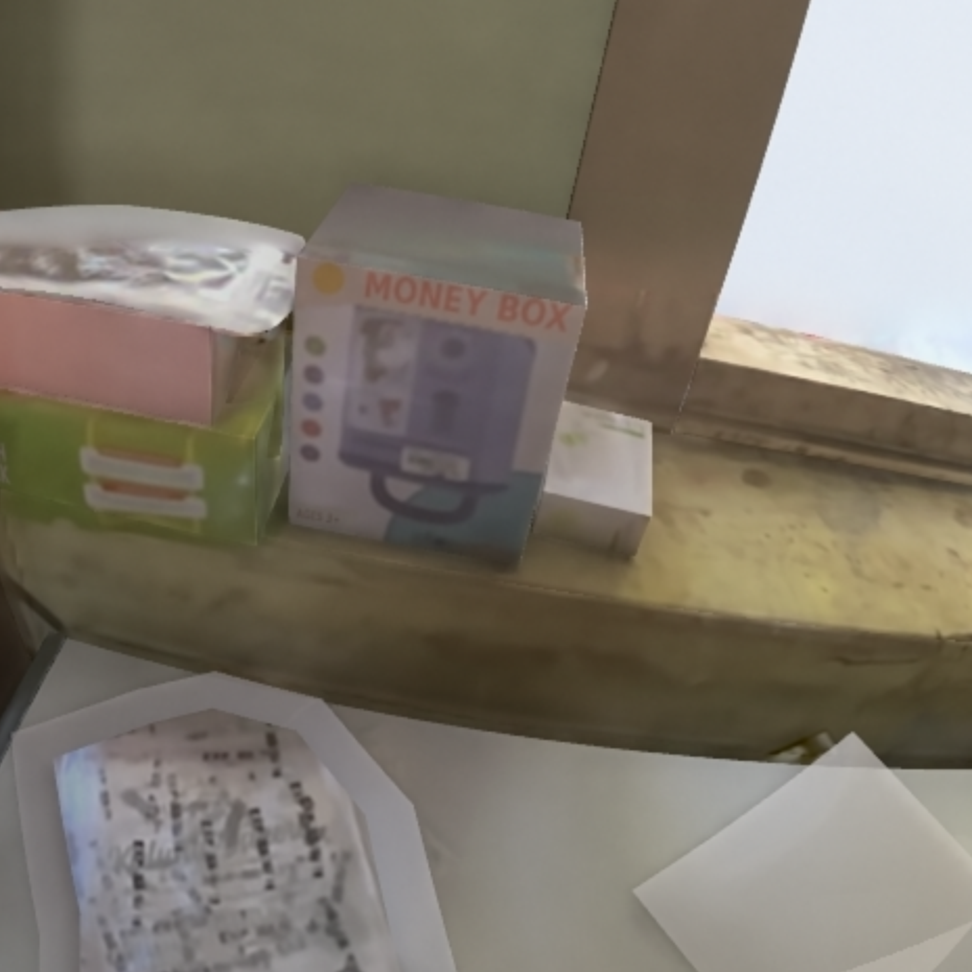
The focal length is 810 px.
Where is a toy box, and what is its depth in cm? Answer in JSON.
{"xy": [421, 329], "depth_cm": 35.9}
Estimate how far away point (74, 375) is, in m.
0.361
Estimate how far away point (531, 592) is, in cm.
43.2
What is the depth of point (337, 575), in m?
0.435
